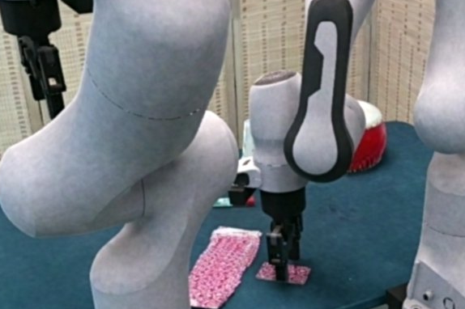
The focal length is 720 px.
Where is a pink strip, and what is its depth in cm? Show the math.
Pixel: (200, 270)
Edges: (190, 272), (240, 277)
Size in the image = √((240 - 190)² + (277 - 272)²) = 50 px
Real size ≈ 8.9 cm
Distance from the camera = focal length × real size / size in the image = 720 × 8.9 / 50 = 128.2 cm
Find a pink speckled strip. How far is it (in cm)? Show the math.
Pixel: (221, 256)
Edges: (200, 255), (252, 259)
Size in the image = √((252 - 200)² + (259 - 255)²) = 52 px
Real size ≈ 9.7 cm
Distance from the camera = focal length × real size / size in the image = 720 × 9.7 / 52 = 134.3 cm
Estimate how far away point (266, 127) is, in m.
1.091
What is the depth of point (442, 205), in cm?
105.3
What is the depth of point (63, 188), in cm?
68.6
